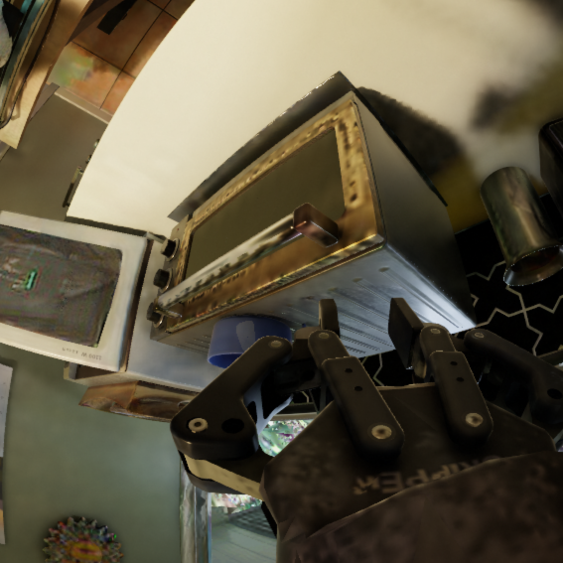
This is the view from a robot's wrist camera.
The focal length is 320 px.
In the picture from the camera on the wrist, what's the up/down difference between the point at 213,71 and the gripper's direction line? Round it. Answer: That's 8 inches up, gripper frame.
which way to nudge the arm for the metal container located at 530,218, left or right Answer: Right, no doubt.
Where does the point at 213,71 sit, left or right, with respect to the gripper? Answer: I'd say left.
